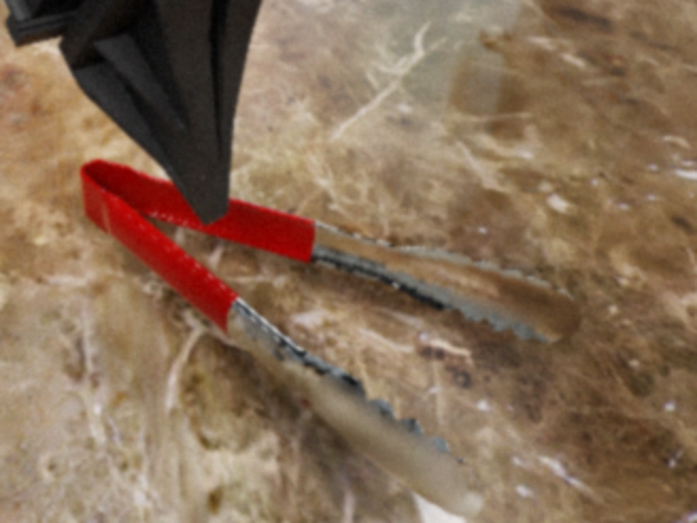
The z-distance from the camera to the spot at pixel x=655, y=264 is 44.4 cm.
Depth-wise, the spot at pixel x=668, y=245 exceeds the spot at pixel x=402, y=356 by 8.1 cm.
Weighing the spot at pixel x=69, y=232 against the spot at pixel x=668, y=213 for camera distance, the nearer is the spot at pixel x=69, y=232.
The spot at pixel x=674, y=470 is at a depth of 35.3 cm.
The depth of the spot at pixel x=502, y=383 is 37.3 cm.
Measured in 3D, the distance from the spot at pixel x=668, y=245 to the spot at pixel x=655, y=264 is 1.9 cm.
